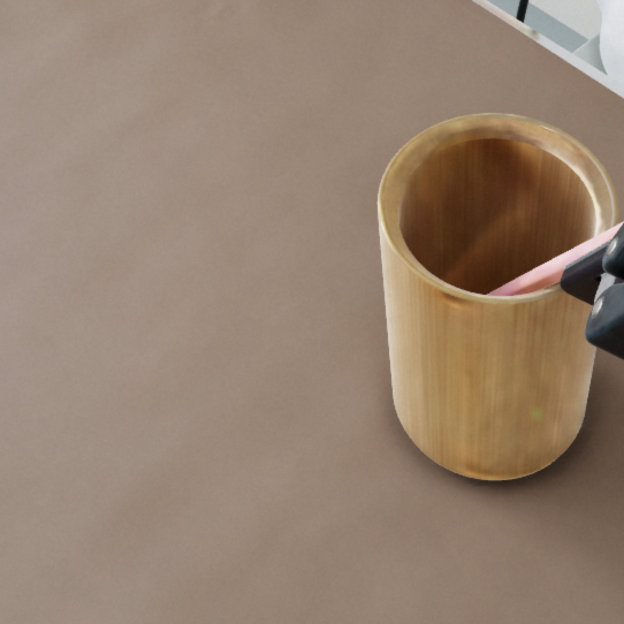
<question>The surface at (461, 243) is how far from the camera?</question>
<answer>0.515 m</answer>
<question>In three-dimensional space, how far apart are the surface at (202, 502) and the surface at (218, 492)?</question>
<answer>0.008 m</answer>
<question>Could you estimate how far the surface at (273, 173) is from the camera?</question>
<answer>0.631 m</answer>
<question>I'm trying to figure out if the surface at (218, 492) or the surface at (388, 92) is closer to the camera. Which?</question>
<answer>The surface at (218, 492)</answer>
